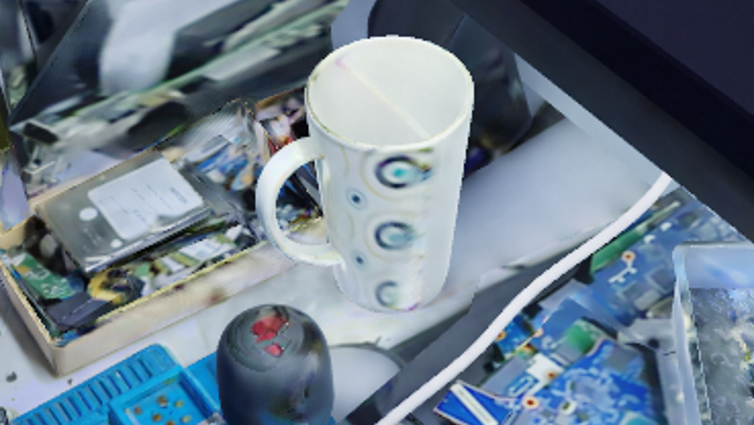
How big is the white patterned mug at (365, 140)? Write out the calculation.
Actual span ≈ 15.5 cm
Edge pixels: (342, 291), (381, 37)
Span in pixels = sqrt((381 - 342)^2 + (291 - 37)^2) = 257 px
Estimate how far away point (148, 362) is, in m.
0.905
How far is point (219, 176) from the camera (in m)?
0.967
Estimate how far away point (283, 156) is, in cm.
82.0
